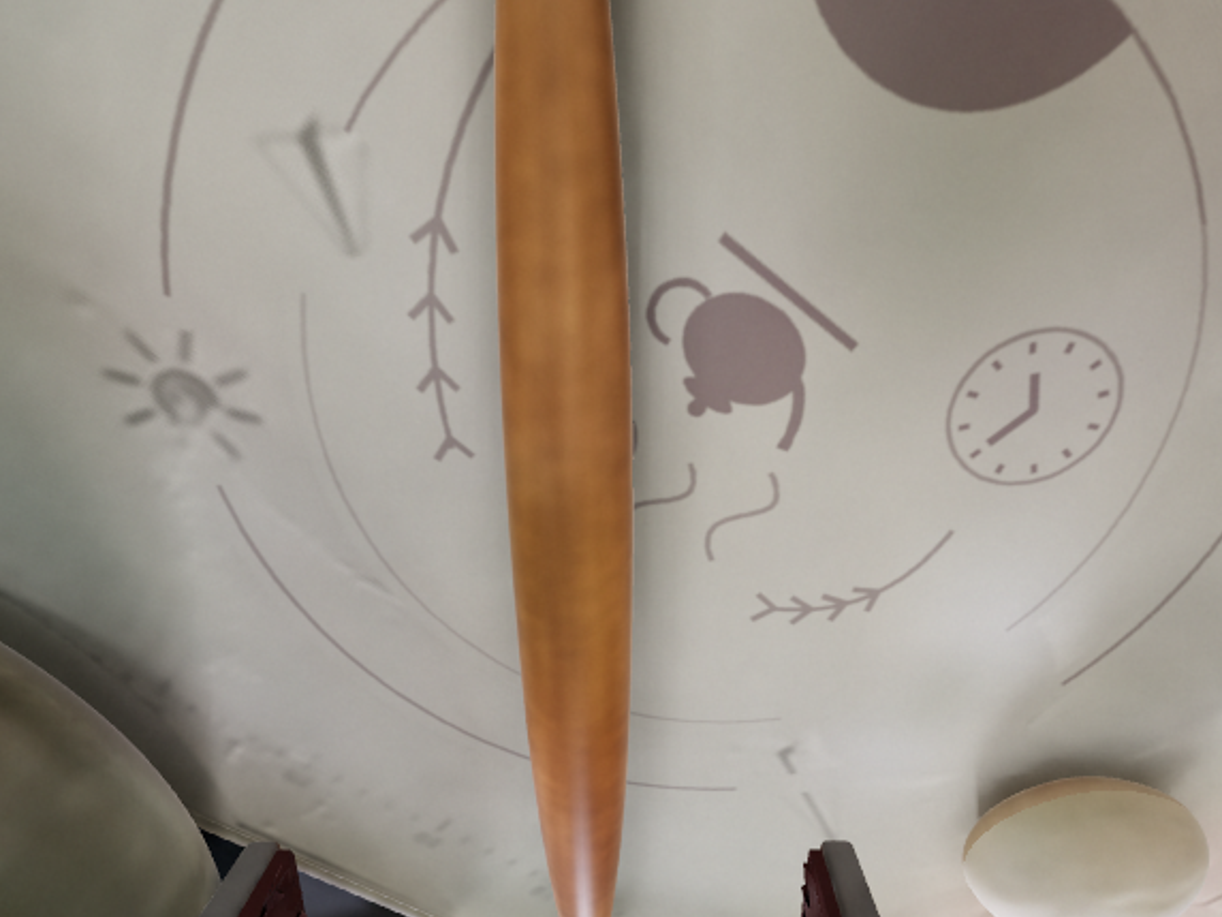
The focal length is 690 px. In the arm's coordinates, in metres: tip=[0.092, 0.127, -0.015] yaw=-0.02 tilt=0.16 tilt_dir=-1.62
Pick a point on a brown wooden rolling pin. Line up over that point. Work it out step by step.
Brown wooden rolling pin: pixel (569, 456)
Where the gripper would land: (576, 676)
Gap right in the image ~ 0.001 m
Gap up in the image ~ 0.058 m
Image right, in the arm's axes = (cos(yaw), sin(yaw)) = (cos(-0.02), sin(-0.02)) = (1.000, -0.020)
Image up, in the arm's axes = (-sin(yaw), cos(yaw)) = (0.020, 1.000)
Move = gap right * image right + gap up * image up = 0.001 * (1.000, -0.020) + 0.058 * (0.020, 1.000) = (0.002, 0.058) m
New position = tip + move = (0.092, 0.127) + (0.002, 0.058) = (0.094, 0.185) m
Distance to move = sqrt(0.002**2 + 0.058**2) = 0.058 m
Lined up before the move (within 0.02 m)? 0.058 >= 0.02, so no
